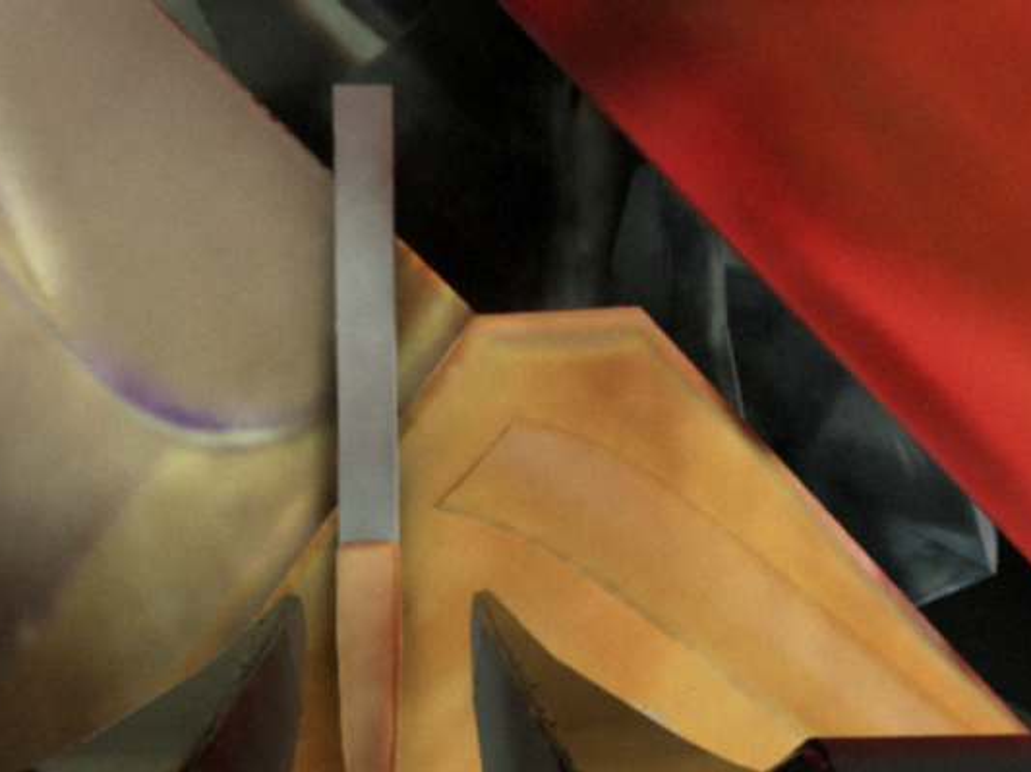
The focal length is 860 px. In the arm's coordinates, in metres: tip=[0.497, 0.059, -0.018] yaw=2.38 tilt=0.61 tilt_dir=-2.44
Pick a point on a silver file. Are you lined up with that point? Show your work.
Silver file: at (376, 594)
Where the gripper would land, going straight down: (378, 541)
Error right in the picture ≈ -0.001 m
Error up in the picture ≈ -0.009 m
Picture right, in the arm's axes = (cos(yaw), sin(yaw)) = (cos(2.38), sin(2.38)) = (-0.724, 0.690)
Picture up, in the arm's axes = (-sin(yaw), cos(yaw)) = (-0.690, -0.724)
Move = error right × picture right + error up × picture up = -0.001 × (-0.724, 0.690) + (-0.009) × (-0.690, -0.724) = (0.007, 0.006) m
Goal = tip + move = (0.497, 0.059) + (0.007, 0.006) = (0.504, 0.065) m
Length of the move = √(0.007² + 0.006²) = 0.009 m
Lined up (within 0.02 m)? 0.009 < 0.02, so yes
